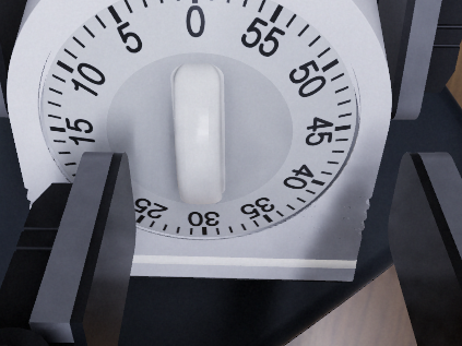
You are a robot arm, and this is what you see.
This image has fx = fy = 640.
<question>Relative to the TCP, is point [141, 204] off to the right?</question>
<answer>no</answer>
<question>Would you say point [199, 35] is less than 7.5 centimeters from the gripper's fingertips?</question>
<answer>yes</answer>
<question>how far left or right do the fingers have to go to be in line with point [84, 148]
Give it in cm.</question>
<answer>left by 3.6 centimeters</answer>
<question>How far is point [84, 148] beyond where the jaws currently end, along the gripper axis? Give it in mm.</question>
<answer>23 millimeters</answer>
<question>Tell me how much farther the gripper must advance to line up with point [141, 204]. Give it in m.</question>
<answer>0.022 meters</answer>
